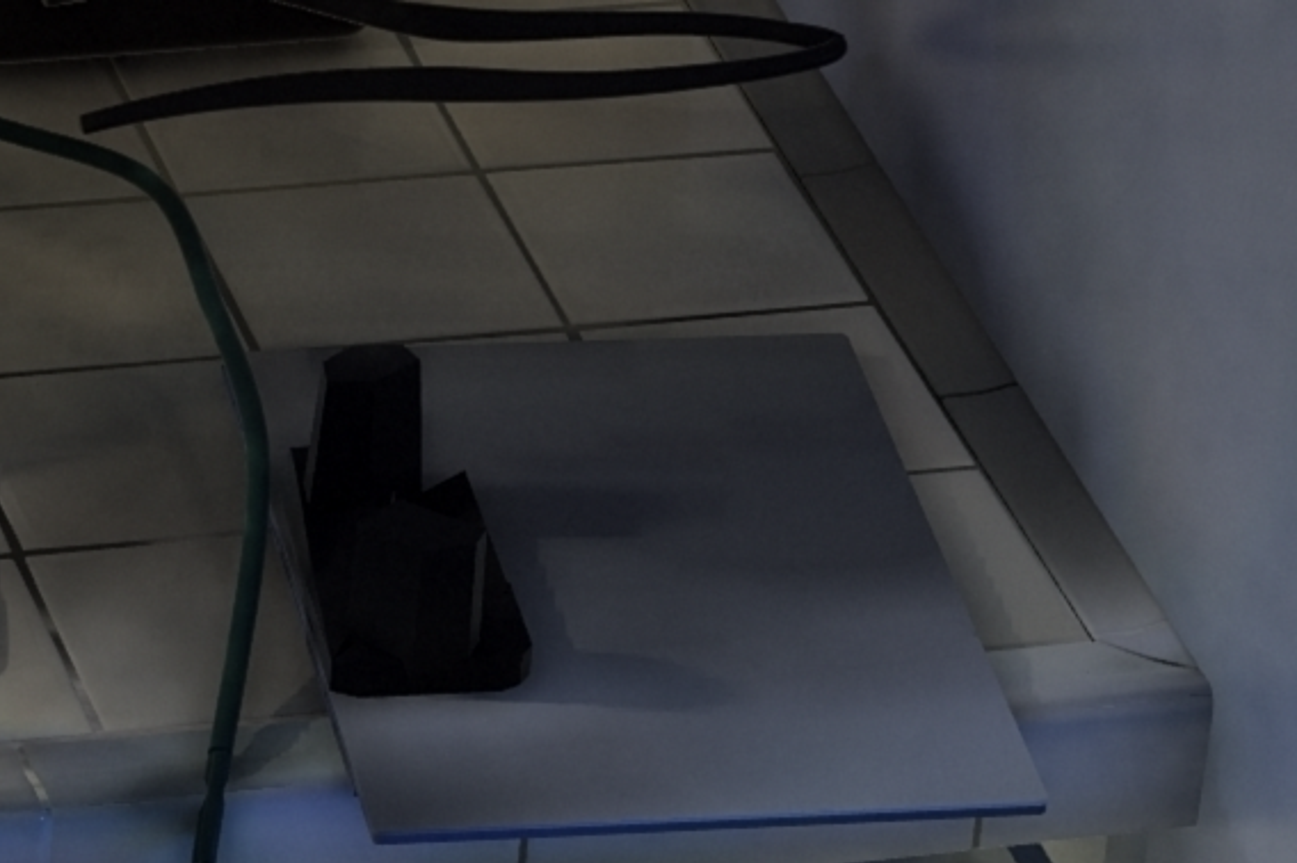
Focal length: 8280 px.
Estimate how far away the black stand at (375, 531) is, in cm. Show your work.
Actual span ≈ 6.4 cm
Edges: (294, 552), (478, 505)
Span in the image = √((478 − 294)² + (552 − 505)²) = 190 px
Depth = focal length × actual span ÷ span in the image = 8280 × 6.4 ÷ 190 = 278.9 cm
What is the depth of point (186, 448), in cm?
274.2
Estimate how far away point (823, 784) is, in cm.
259.3
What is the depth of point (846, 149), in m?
2.95
